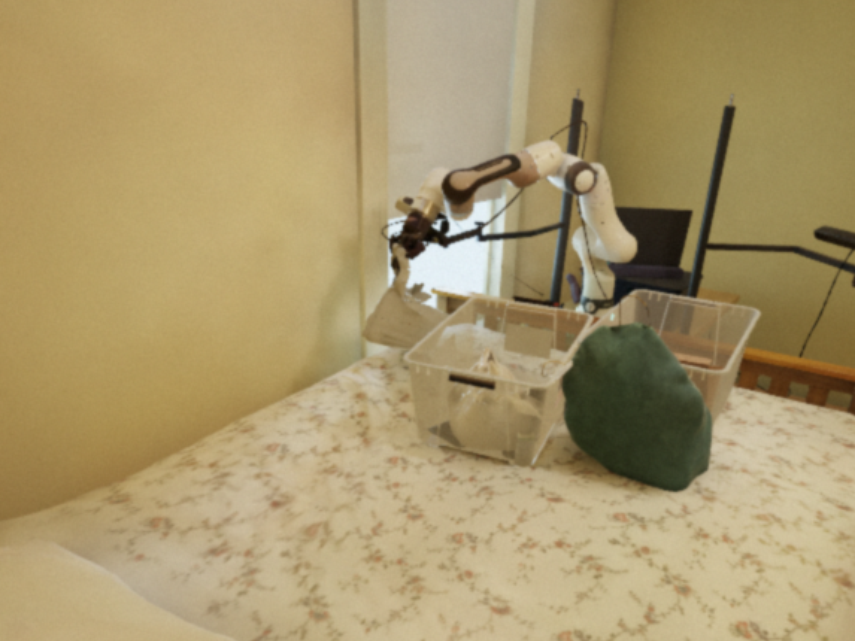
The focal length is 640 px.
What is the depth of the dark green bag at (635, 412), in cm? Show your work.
True size ≈ 40.7 cm
Opposite edges: (580, 345), (692, 481)
Size in pixels = √((692 − 580)² + (481 − 345)²) = 176 px
Depth = focal length × true size / size in pixels = 640 × 40.7 / 176 = 148.0 cm
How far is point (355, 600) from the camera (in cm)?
114.3
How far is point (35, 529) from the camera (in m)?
1.244
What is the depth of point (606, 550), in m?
1.285
